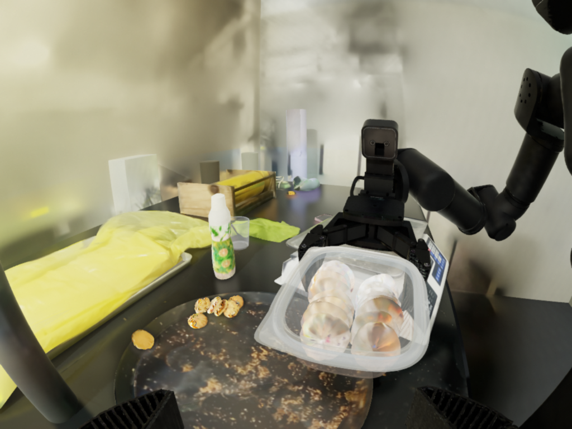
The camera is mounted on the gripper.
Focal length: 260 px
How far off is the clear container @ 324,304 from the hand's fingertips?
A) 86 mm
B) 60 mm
A

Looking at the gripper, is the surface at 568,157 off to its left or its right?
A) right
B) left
A

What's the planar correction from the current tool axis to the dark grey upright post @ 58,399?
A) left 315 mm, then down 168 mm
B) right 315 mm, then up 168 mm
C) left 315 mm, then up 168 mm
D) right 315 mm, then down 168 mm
A

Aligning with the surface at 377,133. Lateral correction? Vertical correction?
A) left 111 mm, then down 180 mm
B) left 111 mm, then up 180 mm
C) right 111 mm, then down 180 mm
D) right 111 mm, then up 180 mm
D

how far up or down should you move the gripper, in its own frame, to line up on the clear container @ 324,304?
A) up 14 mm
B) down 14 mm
A

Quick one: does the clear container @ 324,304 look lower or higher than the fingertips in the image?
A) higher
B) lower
A

